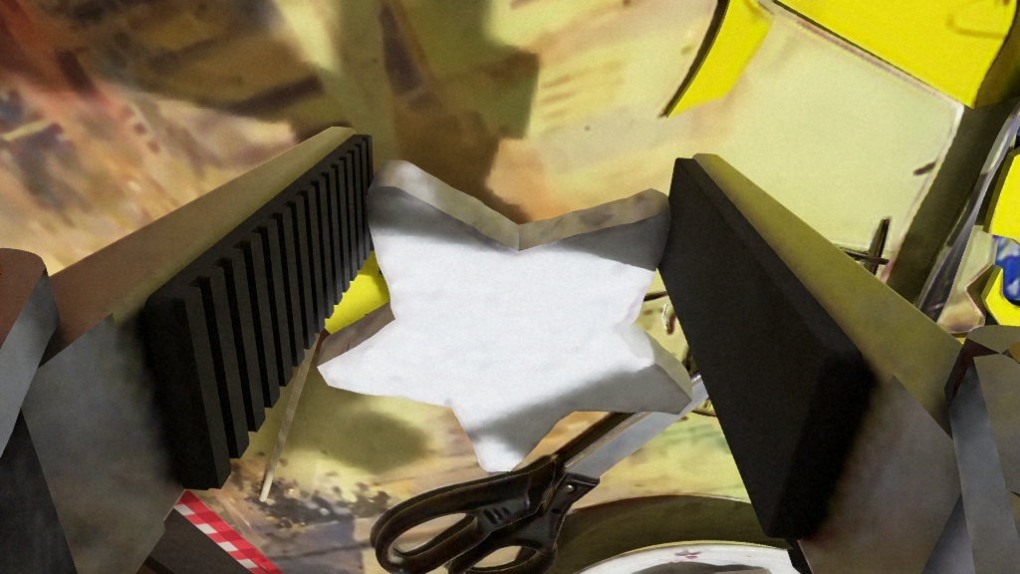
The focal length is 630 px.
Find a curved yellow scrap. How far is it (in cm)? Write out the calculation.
Location: (705, 84)
Opposite edges: (705, 54), (742, 74)
Size in pixels = sqrt((742 - 705)^2 + (74 - 54)^2) = 42 px
Real size ≈ 1.1 cm
Depth = focal length * real size / size in pixels = 630 * 1.1 / 42 = 16.5 cm
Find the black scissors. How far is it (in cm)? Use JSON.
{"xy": [507, 505], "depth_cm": 26.3}
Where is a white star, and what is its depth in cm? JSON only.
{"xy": [546, 355], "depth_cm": 12.5}
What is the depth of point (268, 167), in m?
0.081
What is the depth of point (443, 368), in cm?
12.9
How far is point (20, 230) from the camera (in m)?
0.197
